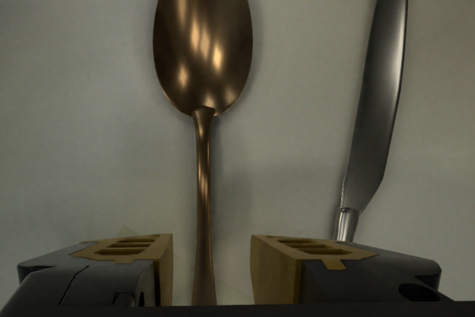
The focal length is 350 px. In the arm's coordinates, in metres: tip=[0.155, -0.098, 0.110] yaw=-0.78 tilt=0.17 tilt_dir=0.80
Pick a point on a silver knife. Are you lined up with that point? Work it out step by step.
Silver knife: pixel (388, 12)
Where the gripper would land: (208, 231)
Gap right in the image ≈ 0.083 m
Gap up in the image ≈ 0.101 m
Image right, in the arm's axes = (cos(yaw), sin(yaw)) = (cos(-0.78), sin(-0.78)) = (0.711, -0.703)
Image up, in the arm's axes = (-sin(yaw), cos(yaw)) = (0.703, 0.711)
Move = gap right * image right + gap up * image up = 0.083 * (0.711, -0.703) + 0.101 * (0.703, 0.711) = (0.130, 0.013) m
Target = tip + move = (0.155, -0.098) + (0.130, 0.013) = (0.285, -0.085) m
Distance to move = sqrt(0.130^2 + 0.013^2) = 0.131 m
Lined up (within 0.02 m)? 0.131 >= 0.02, so no
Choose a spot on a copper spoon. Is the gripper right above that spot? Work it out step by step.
Copper spoon: pixel (188, 37)
Where the gripper would land: (208, 231)
Gap right in the image ≈ -0.009 m
Gap up in the image ≈ 0.089 m
Image right, in the arm's axes = (cos(yaw), sin(yaw)) = (cos(-0.78), sin(-0.78)) = (0.711, -0.703)
Image up, in the arm's axes = (-sin(yaw), cos(yaw)) = (0.703, 0.711)
Move = gap right * image right + gap up * image up = -0.009 * (0.711, -0.703) + 0.089 * (0.703, 0.711) = (0.056, 0.070) m
Target = tip + move = (0.155, -0.098) + (0.056, 0.070) = (0.211, -0.028) m
Distance to move = sqrt(0.056^2 + 0.070^2) = 0.090 m
Lined up (within 0.02 m)? 0.090 >= 0.02, so no
